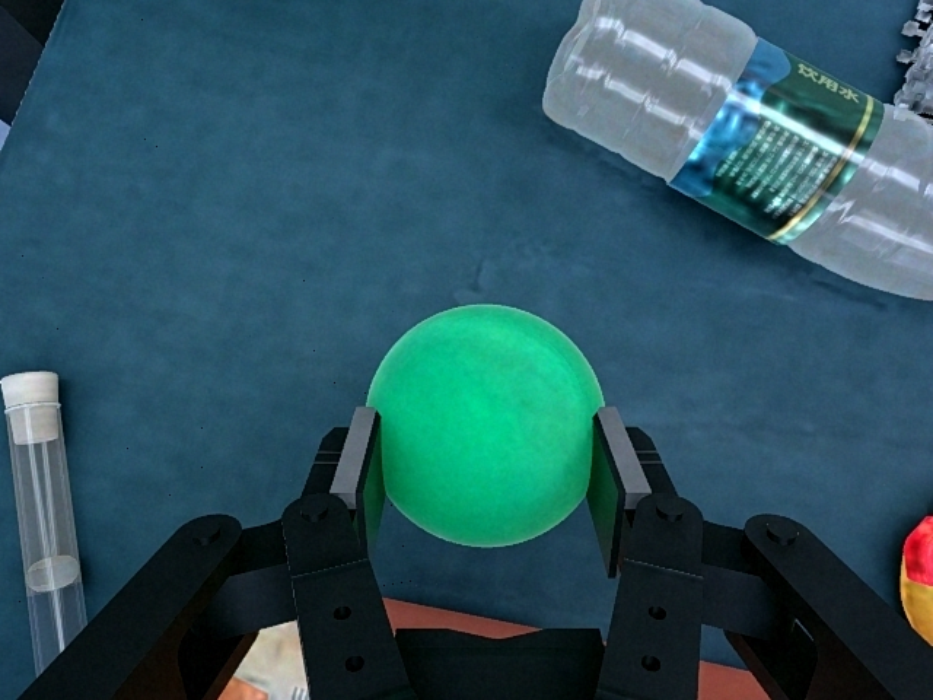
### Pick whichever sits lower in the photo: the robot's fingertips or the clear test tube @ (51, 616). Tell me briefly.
In the photo, the clear test tube @ (51, 616) appears lower than the robot's fingertips.

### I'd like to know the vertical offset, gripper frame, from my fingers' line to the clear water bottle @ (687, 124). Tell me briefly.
A correction of 6.3 cm up.

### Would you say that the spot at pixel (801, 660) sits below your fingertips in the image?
Yes.

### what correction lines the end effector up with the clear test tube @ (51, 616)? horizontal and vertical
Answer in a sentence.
You'd go 16.3 cm to the left and 10.7 cm down.

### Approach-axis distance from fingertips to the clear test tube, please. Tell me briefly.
About 4.7 cm.

